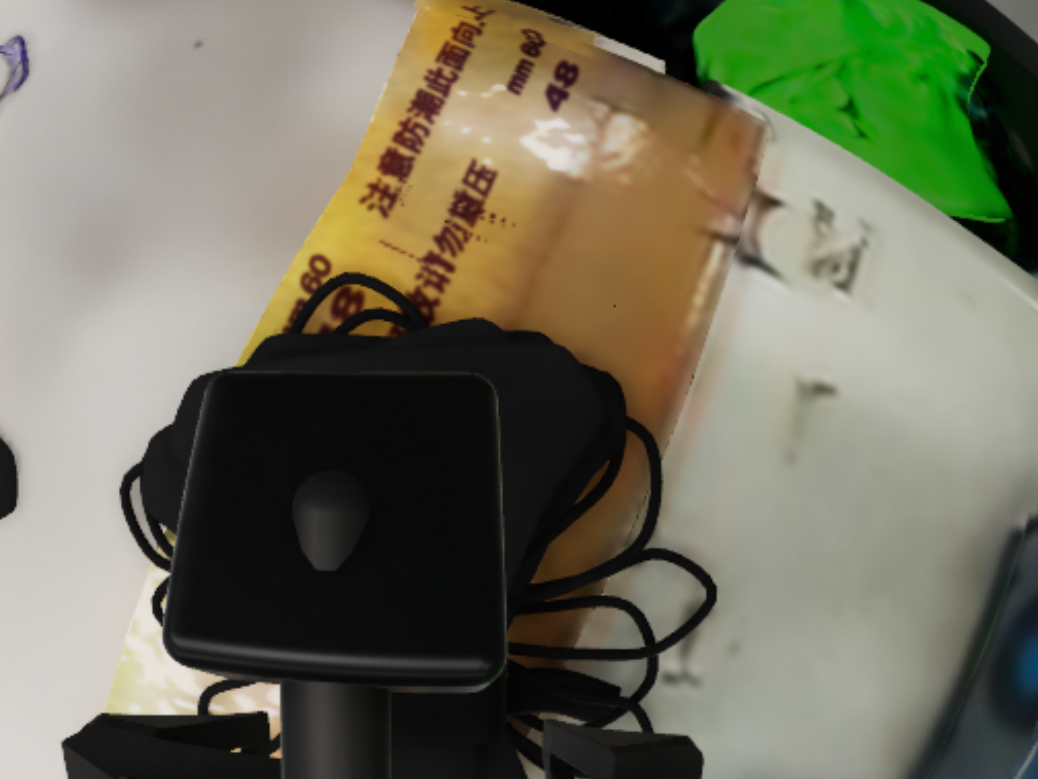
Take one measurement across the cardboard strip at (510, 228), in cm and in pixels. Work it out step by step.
True span ≈ 17.7 cm
Edges: (348, 174), (719, 298)
Apparent span = √((719 − 348)² + (298 − 174)²) = 391 px
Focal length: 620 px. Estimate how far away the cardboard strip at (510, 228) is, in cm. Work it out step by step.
Depth = focal length × true span ÷ apparent span = 620 × 17.7 ÷ 391 = 28.1 cm
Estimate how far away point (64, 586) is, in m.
0.247
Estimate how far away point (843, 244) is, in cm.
27.7
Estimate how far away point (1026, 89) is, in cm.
61.6
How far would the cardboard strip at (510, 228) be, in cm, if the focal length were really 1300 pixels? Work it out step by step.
Depth = focal length × true span ÷ apparent span = 1300 × 17.7 ÷ 391 = 58.8 cm
